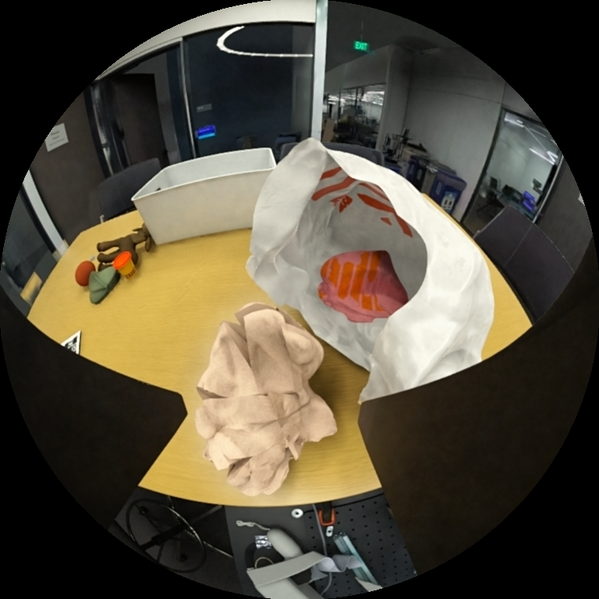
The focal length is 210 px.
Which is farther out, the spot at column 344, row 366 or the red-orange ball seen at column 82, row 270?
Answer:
red-orange ball seen at column 82, row 270
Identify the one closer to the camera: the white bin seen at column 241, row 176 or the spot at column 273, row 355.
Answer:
spot at column 273, row 355
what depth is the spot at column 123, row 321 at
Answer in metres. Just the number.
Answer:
0.333
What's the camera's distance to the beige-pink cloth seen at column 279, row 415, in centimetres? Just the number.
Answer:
18.3
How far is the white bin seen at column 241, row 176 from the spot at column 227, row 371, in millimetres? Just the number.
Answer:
404
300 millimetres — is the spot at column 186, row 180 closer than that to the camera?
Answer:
No.
